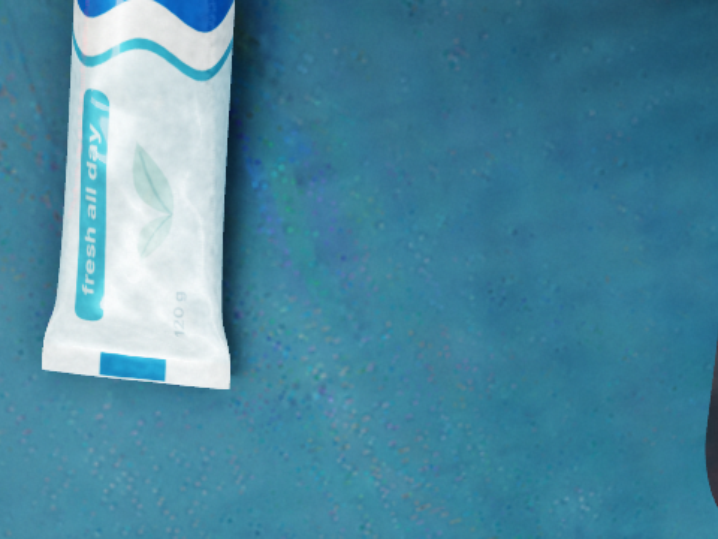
point (72, 369) distance from viewpoint	11.0 inches.
the toothpaste tube near (132, 258) z distance from camera	10.1 inches.
point (219, 42) depth	9.3 inches.
camera-to-point (132, 183) distance	9.6 inches.
distance point (132, 282) to the toothpaste tube near (132, 258)	0.3 inches.
point (196, 307) camera depth	10.6 inches.
